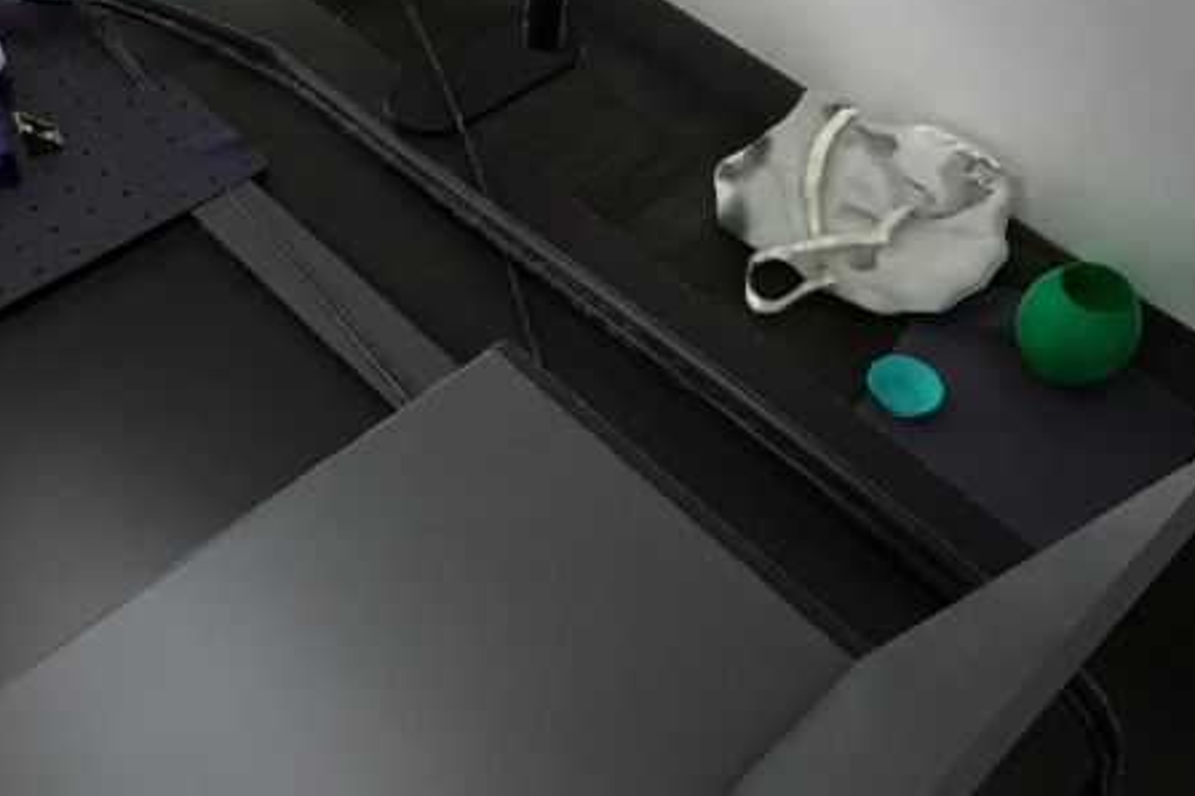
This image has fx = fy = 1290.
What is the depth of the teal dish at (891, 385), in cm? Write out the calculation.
Real size ≈ 9.0 cm
Edge pixels: (869, 385), (940, 385)
Size in the image = 940 - 869 = 71 px
Distance = focal length · real size / size in the image = 1290 · 9.0 / 71 = 163.5 cm
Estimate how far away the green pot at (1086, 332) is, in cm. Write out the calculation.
Real size ≈ 16.4 cm
Edge pixels: (1078, 261), (1078, 381)
Size in the image = 381 - 261 = 120 px
Distance = focal length · real size / size in the image = 1290 · 16.4 / 120 = 176.3 cm
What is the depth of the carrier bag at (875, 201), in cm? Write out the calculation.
Real size ≈ 41.5 cm
Edge pixels: (716, 198), (1015, 205)
Size in the image = √((1015 - 716)² + (205 - 198)²) = 299 px
Distance = focal length · real size / size in the image = 1290 · 41.5 / 299 = 179.0 cm
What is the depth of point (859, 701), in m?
0.427
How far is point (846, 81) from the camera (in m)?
1.950
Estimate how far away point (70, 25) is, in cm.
95.1
